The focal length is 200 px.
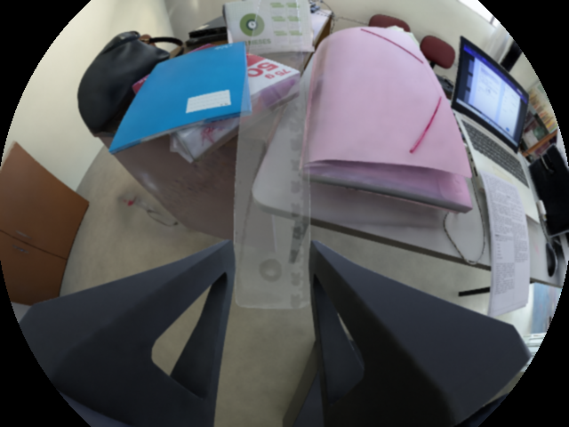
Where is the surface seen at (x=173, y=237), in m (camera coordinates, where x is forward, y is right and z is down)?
(0.973, -0.610, 0.135)

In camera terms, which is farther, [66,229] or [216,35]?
[66,229]

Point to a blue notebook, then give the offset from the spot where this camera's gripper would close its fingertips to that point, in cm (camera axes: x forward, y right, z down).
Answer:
(198, 95), offset (13.2, -10.9, -17.5)

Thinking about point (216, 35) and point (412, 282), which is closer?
point (216, 35)

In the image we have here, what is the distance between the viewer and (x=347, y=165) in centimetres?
19.8

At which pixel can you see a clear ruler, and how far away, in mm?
(270,245), 85 mm

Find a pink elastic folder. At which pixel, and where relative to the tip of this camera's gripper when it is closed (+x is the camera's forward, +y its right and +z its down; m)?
(397, 119), offset (0.099, 0.135, -0.124)

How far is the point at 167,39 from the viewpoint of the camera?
0.336 meters

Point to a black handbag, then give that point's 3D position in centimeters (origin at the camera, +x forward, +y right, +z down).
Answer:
(131, 60), at (27.8, -37.9, -37.9)

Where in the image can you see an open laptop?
(488, 122)

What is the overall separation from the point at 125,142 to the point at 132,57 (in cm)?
35.7

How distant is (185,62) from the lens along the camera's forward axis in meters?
0.272

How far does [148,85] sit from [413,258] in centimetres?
128.6

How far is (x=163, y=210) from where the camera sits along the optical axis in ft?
3.404

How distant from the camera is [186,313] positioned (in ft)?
2.688

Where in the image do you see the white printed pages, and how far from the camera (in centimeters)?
(507, 197), 23.9 centimeters

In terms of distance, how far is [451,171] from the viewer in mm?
169

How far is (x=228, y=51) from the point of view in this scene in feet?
0.925

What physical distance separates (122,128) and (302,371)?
1057mm

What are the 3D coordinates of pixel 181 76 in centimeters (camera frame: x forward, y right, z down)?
(24.5, -17.1, -22.8)

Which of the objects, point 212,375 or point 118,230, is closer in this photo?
point 212,375

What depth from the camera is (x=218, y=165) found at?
14.14 inches

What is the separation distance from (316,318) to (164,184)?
1.923ft
